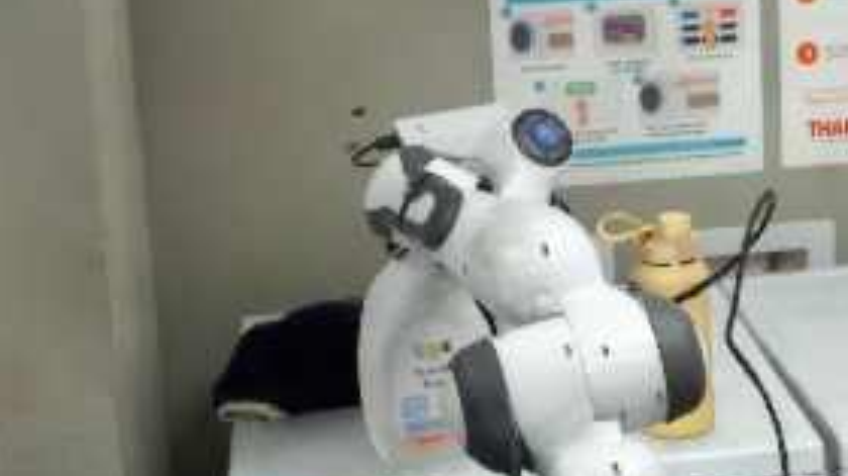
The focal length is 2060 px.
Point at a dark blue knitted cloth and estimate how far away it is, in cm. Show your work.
Position in the image: (280, 356)
Endpoints: (289, 312), (289, 420)
Span in pixels = 420 - 312 = 108 px
Real span: about 13.2 cm
Distance = focal length * real span / span in pixels = 2060 * 13.2 / 108 = 251.8 cm
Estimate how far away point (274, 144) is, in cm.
298.5
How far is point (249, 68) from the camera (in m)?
2.955
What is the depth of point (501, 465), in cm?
165.2
